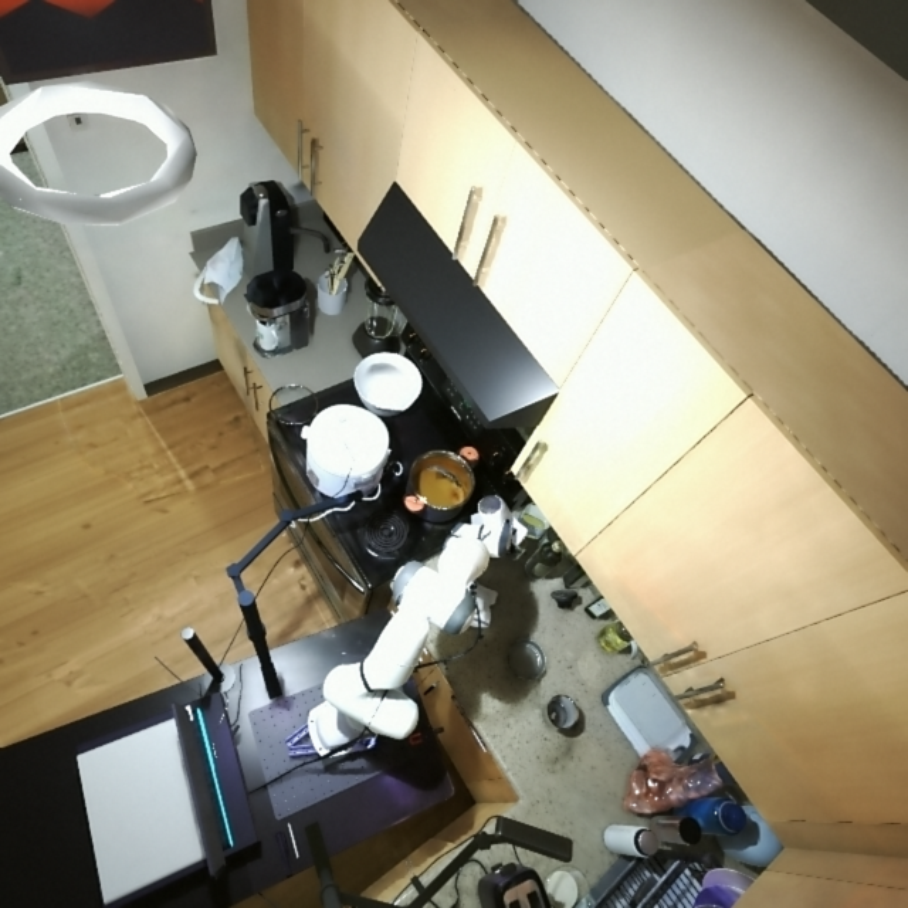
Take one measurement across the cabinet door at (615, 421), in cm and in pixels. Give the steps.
Physical size ≈ 29.4 cm
Edges: (570, 372), (663, 474)
Size in the image = √((663 - 570)² + (474 - 372)²) = 138 px
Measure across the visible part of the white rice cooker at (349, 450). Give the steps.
Physical size ≈ 26.7 cm
Edges: (306, 457), (388, 444)
Size in the image = √((388 - 306)² + (457 - 444)²) = 83 px
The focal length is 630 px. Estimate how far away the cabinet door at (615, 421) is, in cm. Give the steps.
Distance from the camera = focal length · physical size / size in the image = 630 · 29.4 / 138 = 134.2 cm
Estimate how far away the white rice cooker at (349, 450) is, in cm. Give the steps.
Distance from the camera = focal length · physical size / size in the image = 630 · 26.7 / 83 = 202.7 cm
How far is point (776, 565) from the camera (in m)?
1.12
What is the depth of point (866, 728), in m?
1.11
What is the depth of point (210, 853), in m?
1.43
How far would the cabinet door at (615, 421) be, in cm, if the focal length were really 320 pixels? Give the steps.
Distance from the camera = focal length · physical size / size in the image = 320 · 29.4 / 138 = 68.2 cm
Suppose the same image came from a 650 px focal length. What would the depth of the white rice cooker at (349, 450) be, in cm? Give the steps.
Distance from the camera = focal length · physical size / size in the image = 650 · 26.7 / 83 = 209.1 cm
